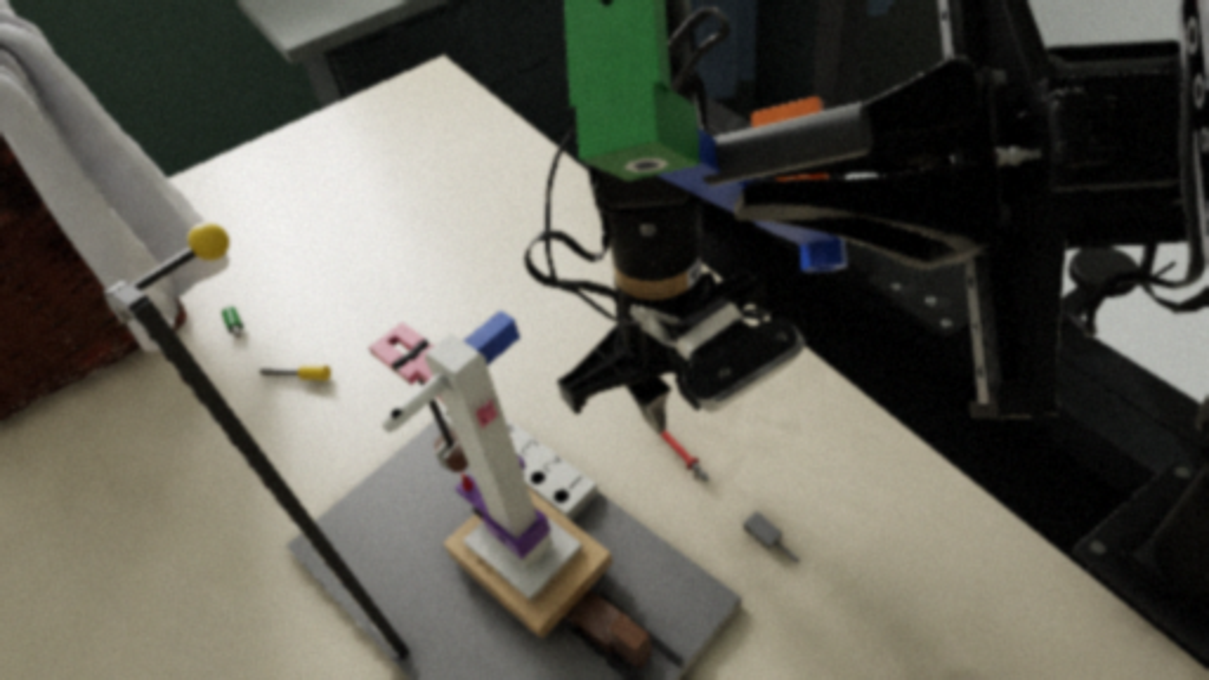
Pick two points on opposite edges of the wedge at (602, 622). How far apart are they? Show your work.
True size: about 6.2 cm
Edges: (577, 602), (646, 658)
Apparent size = sqrt((646 - 577)^2 + (658 - 602)^2) = 89 px
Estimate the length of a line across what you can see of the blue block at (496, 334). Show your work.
True size: about 2.7 cm
Edges: (477, 351), (514, 320)
Apparent size = sqrt((514 - 477)^2 + (351 - 320)^2) = 48 px
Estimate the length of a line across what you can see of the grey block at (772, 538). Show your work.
True size: about 4.7 cm
Edges: (748, 518), (798, 561)
Apparent size = sqrt((798 - 748)^2 + (561 - 518)^2) = 66 px
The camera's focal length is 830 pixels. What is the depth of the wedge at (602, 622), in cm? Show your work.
Depth = focal length * true size / apparent size = 830 * 6.2 / 89 = 57.8 cm
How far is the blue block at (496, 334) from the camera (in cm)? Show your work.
Depth = focal length * true size / apparent size = 830 * 2.7 / 48 = 46.7 cm
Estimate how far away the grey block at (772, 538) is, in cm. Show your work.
Depth = focal length * true size / apparent size = 830 * 4.7 / 66 = 59.1 cm
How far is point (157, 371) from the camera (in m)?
0.807
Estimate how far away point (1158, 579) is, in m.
0.528
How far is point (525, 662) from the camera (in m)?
0.567
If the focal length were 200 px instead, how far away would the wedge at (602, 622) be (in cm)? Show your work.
Depth = focal length * true size / apparent size = 200 * 6.2 / 89 = 13.9 cm
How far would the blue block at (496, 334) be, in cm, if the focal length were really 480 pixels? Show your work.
Depth = focal length * true size / apparent size = 480 * 2.7 / 48 = 27.0 cm
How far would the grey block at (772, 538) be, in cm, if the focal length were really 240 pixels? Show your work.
Depth = focal length * true size / apparent size = 240 * 4.7 / 66 = 17.1 cm
